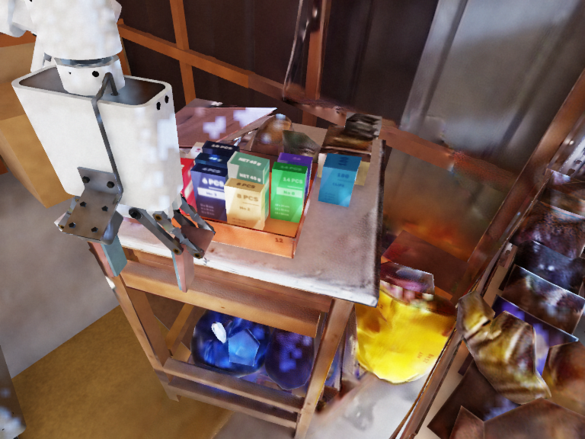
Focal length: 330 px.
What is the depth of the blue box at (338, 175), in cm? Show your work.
Physical size ≈ 8.8 cm
Opposite edges: (333, 204), (343, 154)
Size in pixels = √((343 − 333)² + (204 − 154)²) = 51 px
Depth = focal length × physical size ÷ size in pixels = 330 × 8.8 ÷ 51 = 56.9 cm
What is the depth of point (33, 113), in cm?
20.0
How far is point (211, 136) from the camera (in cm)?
64.0
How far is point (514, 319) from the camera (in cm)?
40.1
